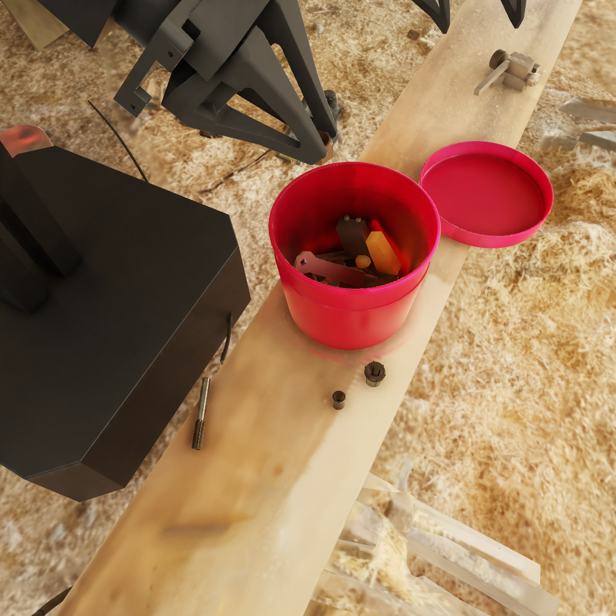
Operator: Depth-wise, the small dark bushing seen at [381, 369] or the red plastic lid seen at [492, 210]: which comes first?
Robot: The small dark bushing.
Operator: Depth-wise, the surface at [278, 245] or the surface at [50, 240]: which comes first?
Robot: The surface at [278, 245].
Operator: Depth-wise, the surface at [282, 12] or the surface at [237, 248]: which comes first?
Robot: The surface at [282, 12].
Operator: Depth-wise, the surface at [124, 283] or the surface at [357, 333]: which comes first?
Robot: The surface at [357, 333].
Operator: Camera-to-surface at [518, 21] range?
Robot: 48.2cm.
